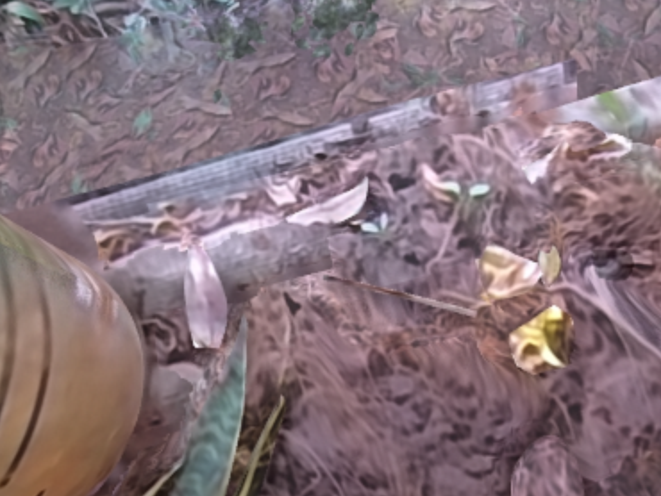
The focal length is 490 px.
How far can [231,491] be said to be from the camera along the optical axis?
25.6cm

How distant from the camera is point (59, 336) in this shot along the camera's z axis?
0.678 ft

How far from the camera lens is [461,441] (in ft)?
0.744

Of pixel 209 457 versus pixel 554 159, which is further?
pixel 554 159

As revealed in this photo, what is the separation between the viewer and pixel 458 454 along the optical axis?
225mm

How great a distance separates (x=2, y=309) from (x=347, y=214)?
20.2cm

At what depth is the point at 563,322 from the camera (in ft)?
0.875

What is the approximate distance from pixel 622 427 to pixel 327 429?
14.3 centimetres

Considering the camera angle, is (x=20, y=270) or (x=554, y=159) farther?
(x=554, y=159)

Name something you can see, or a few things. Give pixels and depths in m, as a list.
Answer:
- crumpled yellow leaf (545,354): 0.255 m
- broad snake plant leaf (202,486): 0.257 m

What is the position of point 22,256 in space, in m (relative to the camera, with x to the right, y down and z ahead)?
(-0.127, 0.004, 0.204)

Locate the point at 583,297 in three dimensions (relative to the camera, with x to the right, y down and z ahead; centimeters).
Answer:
(14.3, 2.8, 27.7)

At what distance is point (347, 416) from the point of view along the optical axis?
9.96 inches

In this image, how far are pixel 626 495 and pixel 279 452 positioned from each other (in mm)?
167

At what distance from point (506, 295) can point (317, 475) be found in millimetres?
144

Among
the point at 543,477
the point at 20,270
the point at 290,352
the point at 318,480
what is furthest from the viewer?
the point at 290,352

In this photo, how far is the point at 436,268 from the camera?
29.7cm

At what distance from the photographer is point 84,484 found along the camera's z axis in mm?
245
